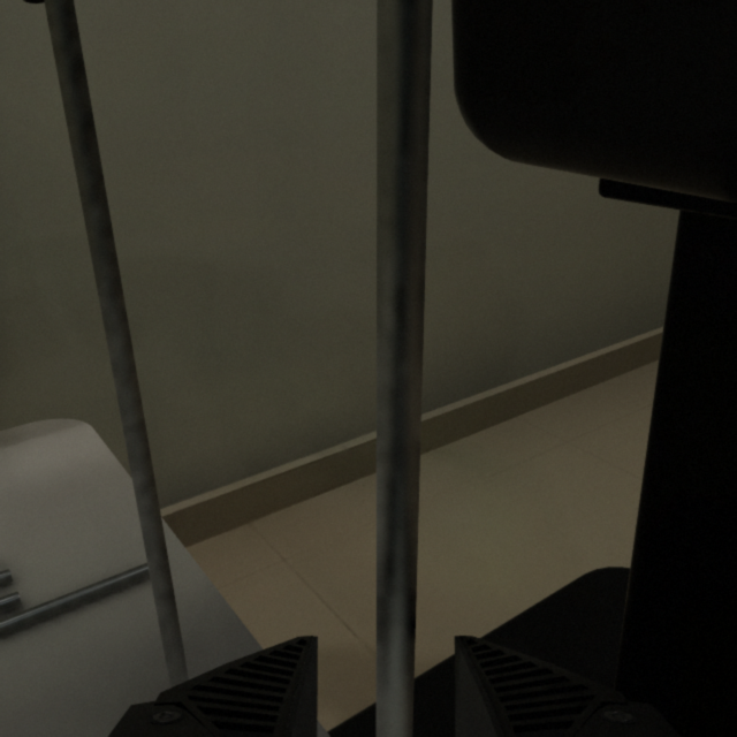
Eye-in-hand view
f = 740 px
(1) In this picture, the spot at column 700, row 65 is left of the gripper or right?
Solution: Right.
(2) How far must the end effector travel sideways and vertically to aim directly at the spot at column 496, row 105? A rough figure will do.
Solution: Right by 2 inches, up by 8 inches.
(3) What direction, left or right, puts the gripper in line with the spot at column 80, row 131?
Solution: Left.
